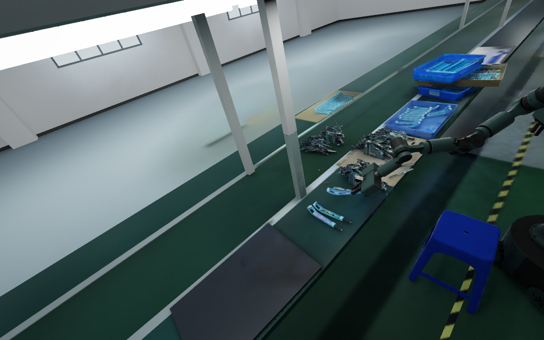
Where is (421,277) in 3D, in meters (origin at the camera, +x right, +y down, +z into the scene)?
(1.028, 0.739, 1.553)

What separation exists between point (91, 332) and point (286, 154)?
53.30 inches

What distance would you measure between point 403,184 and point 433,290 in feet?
3.402

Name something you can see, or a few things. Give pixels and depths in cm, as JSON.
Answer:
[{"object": "green conveyor belt", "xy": [192, 246], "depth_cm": 115.3}, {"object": "stool", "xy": [480, 257], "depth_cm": 115.7}, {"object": "blue tray", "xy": [427, 128], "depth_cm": 152.8}, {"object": "dark grey mat", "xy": [262, 264], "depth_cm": 97.3}]

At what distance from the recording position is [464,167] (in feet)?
7.411

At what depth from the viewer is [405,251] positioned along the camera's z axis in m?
1.718

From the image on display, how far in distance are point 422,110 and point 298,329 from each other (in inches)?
70.70

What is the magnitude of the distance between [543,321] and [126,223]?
2.471 m

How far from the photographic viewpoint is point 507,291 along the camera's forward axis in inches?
54.61

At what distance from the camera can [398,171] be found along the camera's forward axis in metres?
1.257

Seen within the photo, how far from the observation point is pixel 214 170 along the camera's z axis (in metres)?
1.676

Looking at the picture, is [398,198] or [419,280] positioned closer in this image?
[419,280]

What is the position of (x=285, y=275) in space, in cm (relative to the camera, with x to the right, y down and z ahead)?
(5.5, 42.9, 91.0)

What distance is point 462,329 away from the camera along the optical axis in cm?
129.1

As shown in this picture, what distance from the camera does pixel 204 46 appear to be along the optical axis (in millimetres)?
1070

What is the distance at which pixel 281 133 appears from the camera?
6.280ft

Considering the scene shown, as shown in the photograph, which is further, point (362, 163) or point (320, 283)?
point (320, 283)

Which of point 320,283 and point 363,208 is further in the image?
point 320,283
